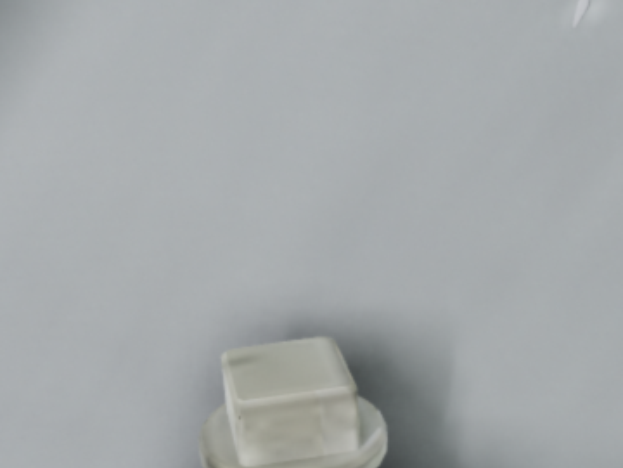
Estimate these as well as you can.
camera-to-plug located at (263, 446) distance - 6.0 inches
dist the point at (279, 453) to the point at (288, 377) - 0.4 inches
the point at (279, 453) z distance from camera - 6.0 inches
